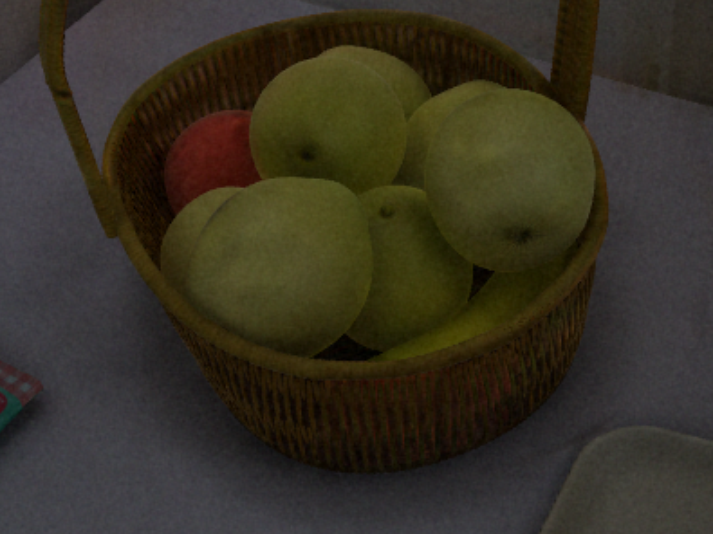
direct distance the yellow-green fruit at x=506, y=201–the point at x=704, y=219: 18.5 centimeters
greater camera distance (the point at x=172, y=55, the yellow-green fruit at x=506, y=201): the point at x=172, y=55
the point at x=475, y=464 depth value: 71.4 centimeters
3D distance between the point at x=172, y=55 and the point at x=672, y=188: 32.0 centimeters
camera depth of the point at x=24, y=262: 84.9 centimeters
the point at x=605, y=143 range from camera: 86.7 centimeters
